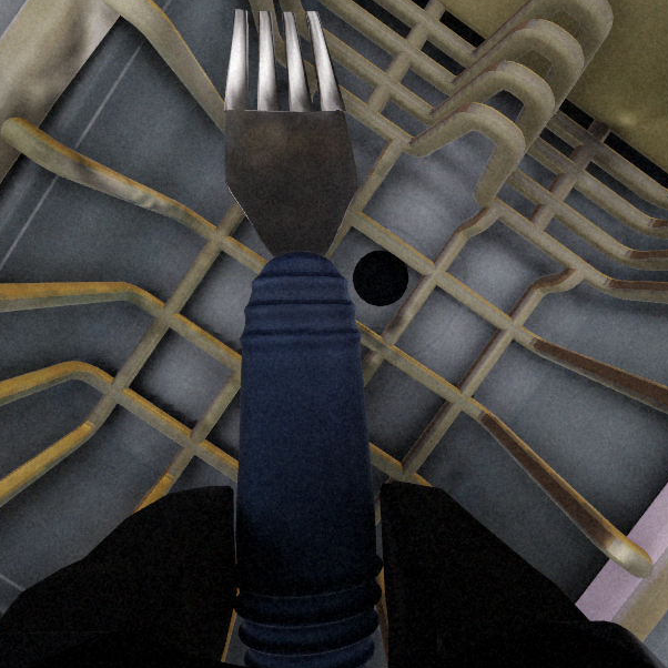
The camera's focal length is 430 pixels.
Input: What is the depth value of the blue handled fork at x=321, y=429? (in cm) Leave out the unit.
Output: 6.8
Input: What is the depth value of the spot at x=608, y=271? (in cm) Leave out the unit.
Output: 12.2
Input: What is the depth value of the yellow dish rack at x=655, y=40? (in cm) Leave out the unit.
Output: 7.6
Input: What is the depth value of the spot at x=534, y=241? (in cm) Leave out the unit.
Output: 10.2
Input: What is the depth value of the spot at x=157, y=287? (in cm) Leave out the unit.
Output: 12.3
Input: What is the depth value of the spot at x=145, y=314? (in cm) Leave out the unit.
Output: 12.4
Input: Say how far the yellow dish rack at x=655, y=40 is from the blue handled fork at x=321, y=429. (in cm) Leave out the unit.
Output: 9.3
Input: How far does the spot at x=63, y=411 lie from the point of view of this shot? (in cm) Leave out the unit.
Output: 12.0
